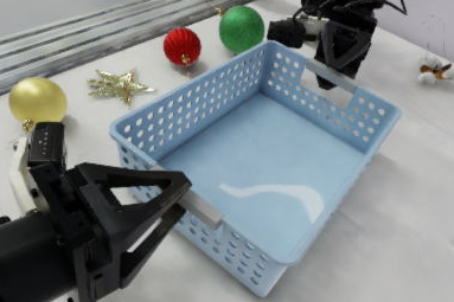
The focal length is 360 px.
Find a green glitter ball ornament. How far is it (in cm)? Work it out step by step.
Pixel: (236, 27)
Edges: (219, 32), (264, 25)
Size in the image = √((264 - 219)² + (32 - 25)²) = 46 px
Real size ≈ 7.5 cm
Distance from the camera = focal length · real size / size in the image = 360 · 7.5 / 46 = 58.7 cm
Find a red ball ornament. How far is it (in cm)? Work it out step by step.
Pixel: (178, 47)
Edges: (182, 27), (182, 66)
Size in the image = 66 - 27 = 39 px
Real size ≈ 5.7 cm
Distance from the camera = focal length · real size / size in the image = 360 · 5.7 / 39 = 52.6 cm
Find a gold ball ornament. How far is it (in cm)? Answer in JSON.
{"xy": [34, 100], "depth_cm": 38.6}
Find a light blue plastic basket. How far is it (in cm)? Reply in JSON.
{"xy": [289, 174], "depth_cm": 45.1}
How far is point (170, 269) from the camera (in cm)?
33.7
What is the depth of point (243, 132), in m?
0.489
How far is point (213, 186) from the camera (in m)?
0.414
